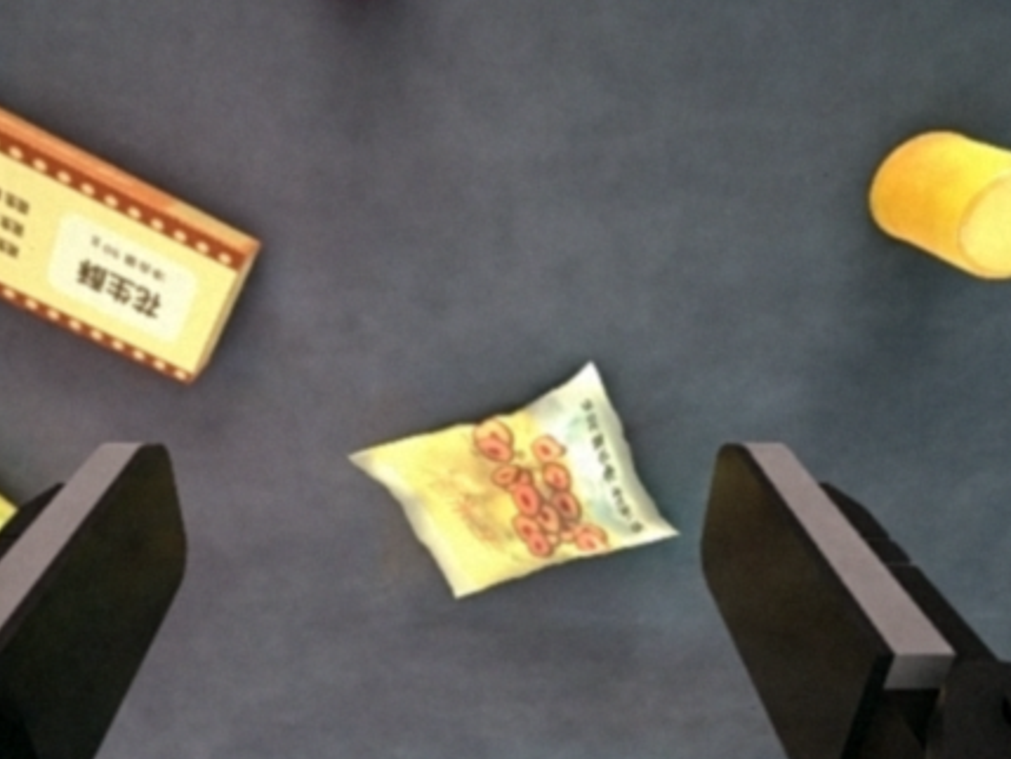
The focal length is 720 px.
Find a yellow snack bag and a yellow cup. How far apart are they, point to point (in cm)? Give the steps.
Yellow snack bag: at (554, 446), depth ≈ 29.1 cm
Yellow cup: at (936, 182), depth ≈ 22.2 cm
Gap across the image ≈ 13.9 cm
Depth gap = 29.1 − 22.2 = 6.9 cm
Total distance = √(gap across the image² + depth gap²) = √(13.9² + 6.9²) = 15.5 cm
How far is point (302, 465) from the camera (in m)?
0.325
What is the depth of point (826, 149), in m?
0.251
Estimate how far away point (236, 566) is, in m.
0.354
